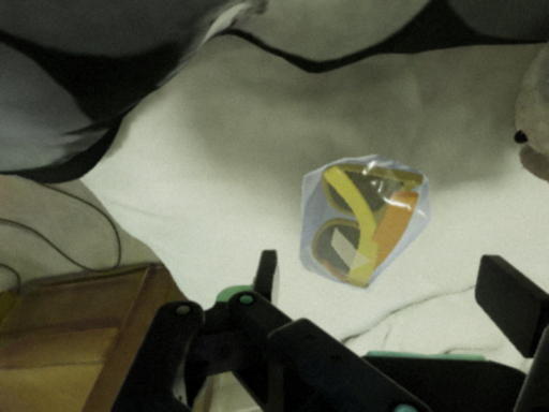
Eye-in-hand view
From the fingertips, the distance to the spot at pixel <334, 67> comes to 0.09 meters.
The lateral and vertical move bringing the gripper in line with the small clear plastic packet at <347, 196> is 0.01 meters left and 0.03 meters up.
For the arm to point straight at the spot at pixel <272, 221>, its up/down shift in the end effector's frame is 0.02 meters down.
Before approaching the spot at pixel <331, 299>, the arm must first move 0.00 meters left and 0.09 meters down.
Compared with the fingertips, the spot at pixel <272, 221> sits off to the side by 0.05 meters left.
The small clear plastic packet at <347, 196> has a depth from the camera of 0.17 meters.
